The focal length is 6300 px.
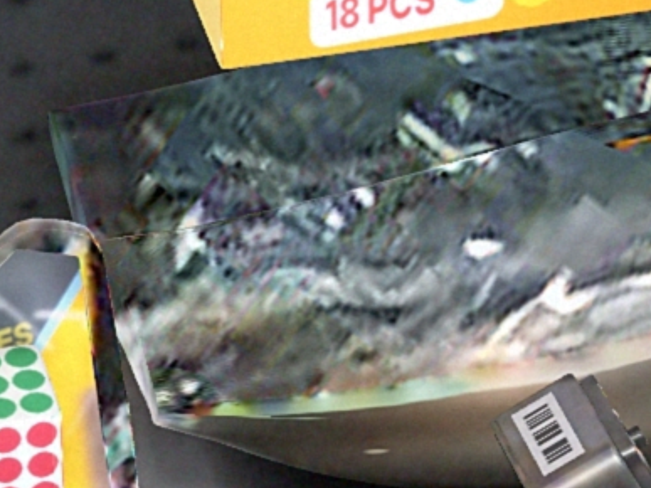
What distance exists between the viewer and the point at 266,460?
5.980ft

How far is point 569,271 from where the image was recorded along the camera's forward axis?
69.13 inches

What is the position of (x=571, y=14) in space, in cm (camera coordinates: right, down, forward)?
(5.5, -5.2, 141.8)

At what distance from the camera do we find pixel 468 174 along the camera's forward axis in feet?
5.86

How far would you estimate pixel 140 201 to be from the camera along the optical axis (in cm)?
181.6

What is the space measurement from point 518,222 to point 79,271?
18.2 cm

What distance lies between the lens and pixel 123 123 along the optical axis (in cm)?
184.7

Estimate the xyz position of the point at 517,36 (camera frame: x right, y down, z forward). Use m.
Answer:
(0.056, -0.061, 1.847)

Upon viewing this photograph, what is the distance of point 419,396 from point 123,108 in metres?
0.15

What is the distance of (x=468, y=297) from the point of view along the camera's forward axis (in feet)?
5.75

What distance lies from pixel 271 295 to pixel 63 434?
120mm

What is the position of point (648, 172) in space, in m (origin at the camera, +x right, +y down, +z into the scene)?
(0.091, -0.020, 1.773)

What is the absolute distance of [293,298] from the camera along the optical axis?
1.76 metres

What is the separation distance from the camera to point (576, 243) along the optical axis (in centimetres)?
176.0

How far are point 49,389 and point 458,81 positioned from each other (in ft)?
0.83

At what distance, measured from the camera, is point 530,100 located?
1.82 meters
